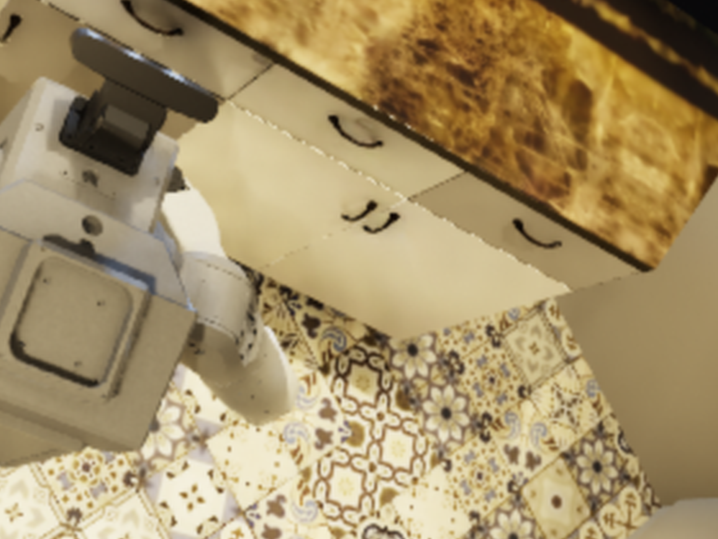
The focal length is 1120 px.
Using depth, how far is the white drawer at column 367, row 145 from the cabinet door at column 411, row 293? ~0.71m
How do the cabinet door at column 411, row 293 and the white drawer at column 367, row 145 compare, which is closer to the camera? the white drawer
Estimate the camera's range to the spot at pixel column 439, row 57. ~2.20m
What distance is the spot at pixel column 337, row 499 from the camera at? ~2.99m
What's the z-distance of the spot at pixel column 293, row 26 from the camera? ~2.02m
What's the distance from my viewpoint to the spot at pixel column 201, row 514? ~2.77m
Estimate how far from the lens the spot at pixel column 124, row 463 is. ~2.68m
